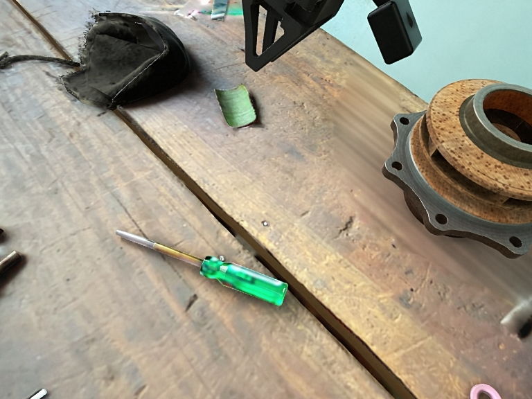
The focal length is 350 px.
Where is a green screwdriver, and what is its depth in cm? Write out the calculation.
Pixel: (213, 267)
Opposite edges: (115, 232), (284, 294)
Size in the image = sqrt((284 - 115)^2 + (294 - 232)^2) = 180 px
True size ≈ 18.3 cm
Distance from the camera = focal length * true size / size in the image = 350 * 18.3 / 180 = 35.6 cm
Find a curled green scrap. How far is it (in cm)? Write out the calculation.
Pixel: (232, 109)
Opposite edges: (221, 111), (251, 99)
Size in the image = sqrt((251 - 221)^2 + (111 - 99)^2) = 32 px
True size ≈ 4.5 cm
Distance from the camera = focal length * true size / size in the image = 350 * 4.5 / 32 = 49.2 cm
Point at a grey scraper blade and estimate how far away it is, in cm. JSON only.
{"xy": [220, 13], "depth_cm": 58.8}
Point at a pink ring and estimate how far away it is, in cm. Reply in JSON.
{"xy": [490, 393], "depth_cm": 30.9}
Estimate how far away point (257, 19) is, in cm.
31.2
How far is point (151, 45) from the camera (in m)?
0.521
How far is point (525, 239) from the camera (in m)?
0.322
